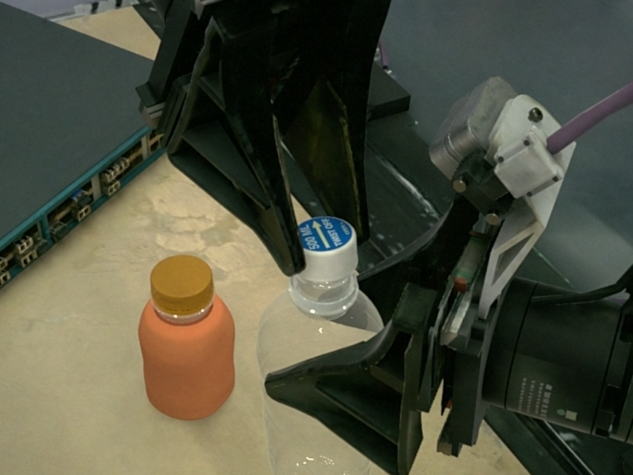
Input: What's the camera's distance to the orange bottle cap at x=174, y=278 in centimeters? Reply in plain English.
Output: 58.1 cm or so.
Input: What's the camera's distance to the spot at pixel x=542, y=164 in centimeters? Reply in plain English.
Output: 30.8 cm or so.
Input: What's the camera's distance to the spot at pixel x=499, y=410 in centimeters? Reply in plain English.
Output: 67.9 cm or so.
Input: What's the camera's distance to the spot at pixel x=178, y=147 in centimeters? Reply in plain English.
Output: 40.1 cm or so.
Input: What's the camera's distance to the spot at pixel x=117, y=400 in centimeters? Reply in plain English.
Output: 65.1 cm or so.
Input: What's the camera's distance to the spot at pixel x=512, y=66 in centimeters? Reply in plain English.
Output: 100.4 cm or so.
